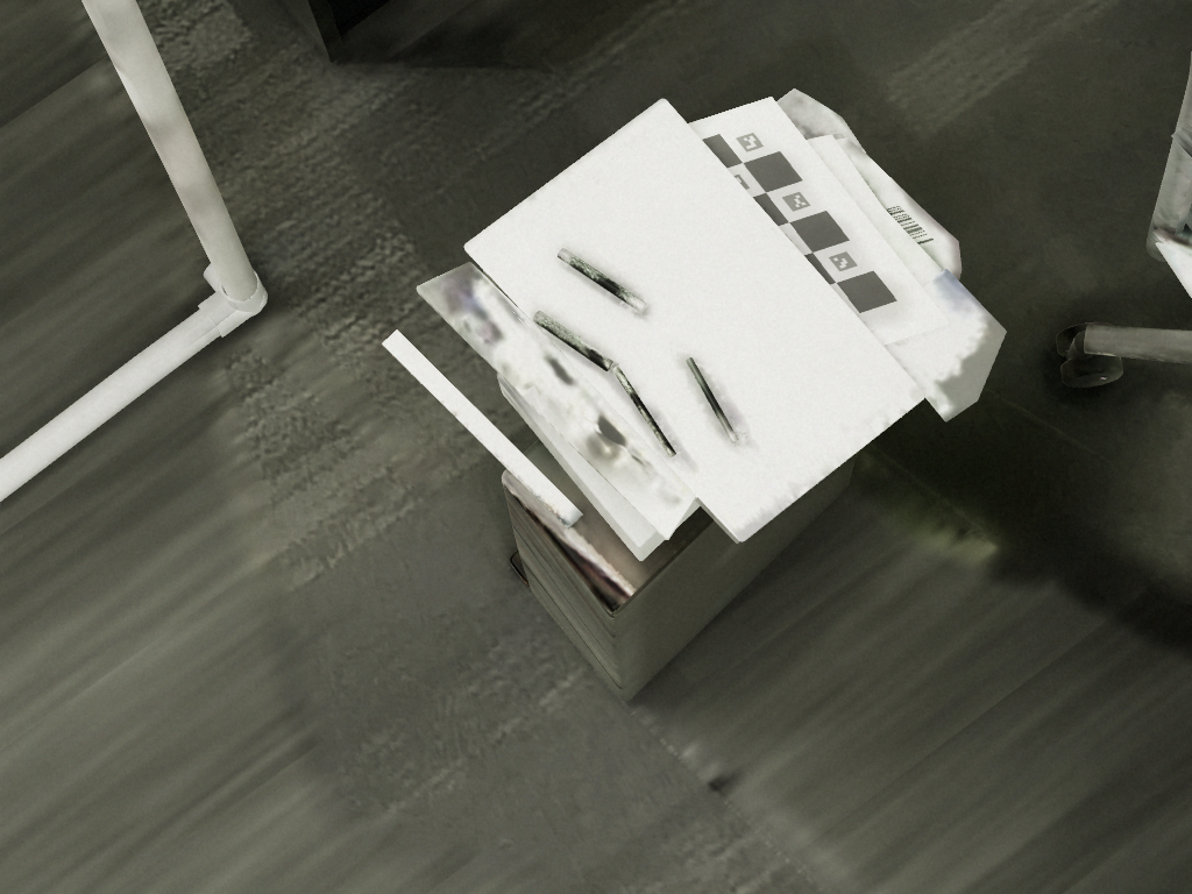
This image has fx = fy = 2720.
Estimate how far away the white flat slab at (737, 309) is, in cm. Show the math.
Physical span ≈ 34.0 cm
Endpoints: (548, 450), (901, 188)
Span in the image = √((901 − 548)² + (450 − 188)²) = 440 px
Distance = focal length × physical span / span in the image = 2720 × 34.0 / 440 = 210.2 cm
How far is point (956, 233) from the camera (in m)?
2.749
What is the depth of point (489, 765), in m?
2.633
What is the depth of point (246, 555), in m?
2.691
